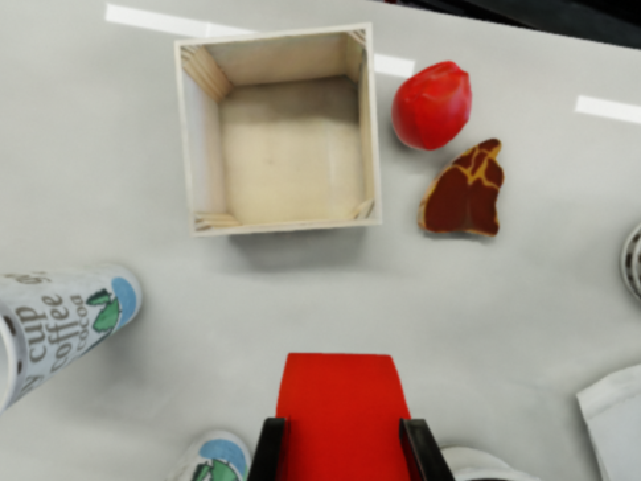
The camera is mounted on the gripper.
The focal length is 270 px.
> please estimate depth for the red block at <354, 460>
73 millimeters
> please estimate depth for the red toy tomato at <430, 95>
181 millimeters
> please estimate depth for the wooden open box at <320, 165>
235 millimeters
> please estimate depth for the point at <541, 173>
232 millimeters
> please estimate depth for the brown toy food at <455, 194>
225 millimeters
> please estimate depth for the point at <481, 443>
259 millimeters
